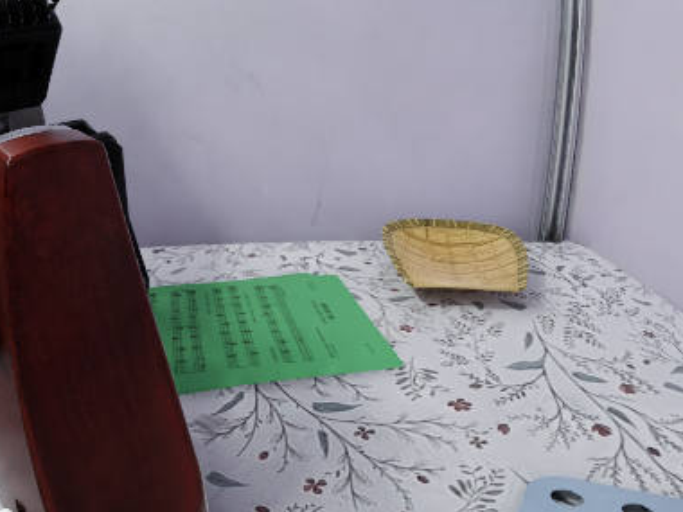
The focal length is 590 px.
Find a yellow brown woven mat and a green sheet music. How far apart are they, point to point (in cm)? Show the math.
Yellow brown woven mat: at (441, 239), depth ~ 71.8 cm
Green sheet music: at (297, 320), depth ~ 53.2 cm
Offset in the image plane ~ 20.4 cm
Depth offset = 71.8 - 53.2 = 18.6 cm
Straight-line distance = sqrt(offset in the image plane**2 + depth offset**2) = sqrt(20.4**2 + 18.6**2) = 27.6 cm
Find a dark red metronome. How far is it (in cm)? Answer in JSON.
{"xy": [45, 241], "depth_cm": 18.9}
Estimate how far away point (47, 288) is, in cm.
19.4
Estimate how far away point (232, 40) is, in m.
0.69
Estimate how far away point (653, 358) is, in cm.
47.8
